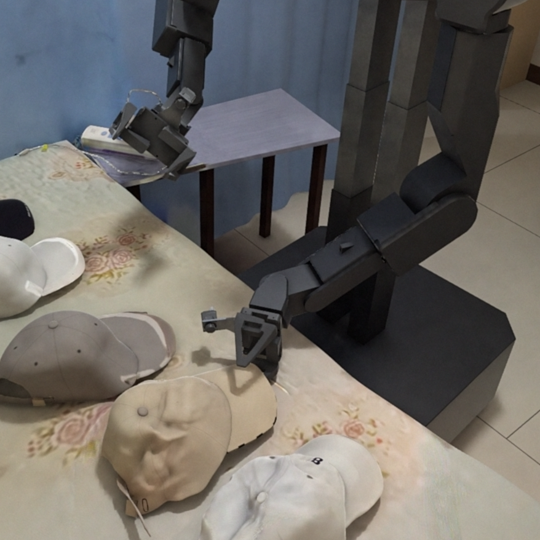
> Measure how much further back the white cap @ x=8, y=291 is relative to the grey cap @ x=69, y=352.
~16.4cm.
> which is deeper the beige cap @ x=177, y=443 or pixel x=369, y=165
Pixel x=369, y=165.
> Checking: how far is pixel x=313, y=412 from my camera right now?
~111.5cm.
> How far do you reckon the grey cap @ x=69, y=352 is from the beige cap @ x=177, y=443?
~22.3cm.
> how far away is pixel x=401, y=229 from the camera in this shot
~112.6cm.
> What's the front-to-back distance from pixel x=218, y=462 to pixel x=33, y=262, relative to the camera?
~27.8cm.
> please estimate depth for pixel x=47, y=222
~146.5cm.
> Pixel x=313, y=412 and the white cap @ x=8, y=291: distance?
~55.1cm.
